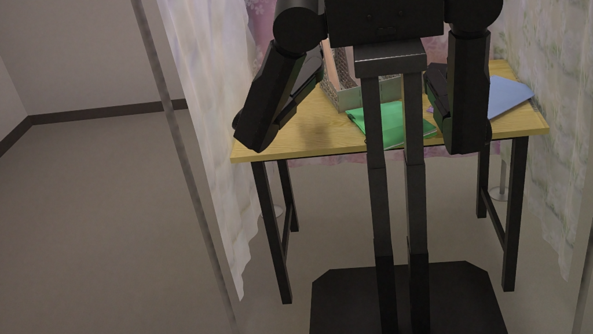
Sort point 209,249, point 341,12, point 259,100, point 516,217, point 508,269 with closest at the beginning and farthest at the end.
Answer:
point 341,12, point 259,100, point 209,249, point 516,217, point 508,269

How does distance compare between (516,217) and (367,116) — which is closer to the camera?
(367,116)

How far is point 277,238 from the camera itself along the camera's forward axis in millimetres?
2007

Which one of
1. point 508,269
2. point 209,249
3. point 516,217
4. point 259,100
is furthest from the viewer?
point 508,269

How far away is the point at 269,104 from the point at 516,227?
1.061 metres

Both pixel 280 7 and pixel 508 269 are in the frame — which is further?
pixel 508 269

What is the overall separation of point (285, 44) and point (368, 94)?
23.6 cm

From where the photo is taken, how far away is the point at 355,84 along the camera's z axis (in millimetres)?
1924

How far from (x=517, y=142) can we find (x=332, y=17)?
0.854 metres

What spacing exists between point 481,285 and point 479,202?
702 mm

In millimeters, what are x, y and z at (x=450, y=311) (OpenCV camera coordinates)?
(492, 461, 1716)

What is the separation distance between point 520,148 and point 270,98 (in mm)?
875

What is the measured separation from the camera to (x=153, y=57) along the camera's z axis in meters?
1.329

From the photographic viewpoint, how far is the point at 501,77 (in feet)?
6.423

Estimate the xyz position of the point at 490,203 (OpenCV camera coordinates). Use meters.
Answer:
(0.818, 0.152, 2.264)

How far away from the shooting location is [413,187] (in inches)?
52.74

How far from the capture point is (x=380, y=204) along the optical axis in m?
1.376

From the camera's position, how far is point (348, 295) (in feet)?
6.035

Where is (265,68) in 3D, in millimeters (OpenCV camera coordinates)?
(-78, -246, 1349)

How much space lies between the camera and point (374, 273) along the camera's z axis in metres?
1.910

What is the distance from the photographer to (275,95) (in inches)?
54.48

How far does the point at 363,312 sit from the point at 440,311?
0.812 ft
